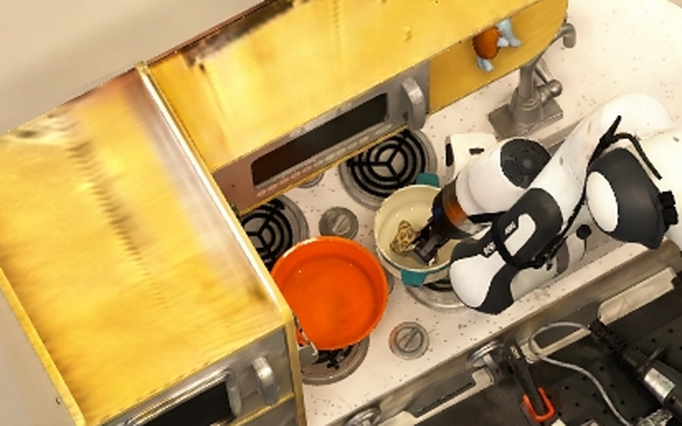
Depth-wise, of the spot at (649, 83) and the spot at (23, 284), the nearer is the spot at (23, 284).
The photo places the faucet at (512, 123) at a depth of 4.02 metres.
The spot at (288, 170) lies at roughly 3.72 metres from the camera.
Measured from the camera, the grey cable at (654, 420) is 3.64 metres away.
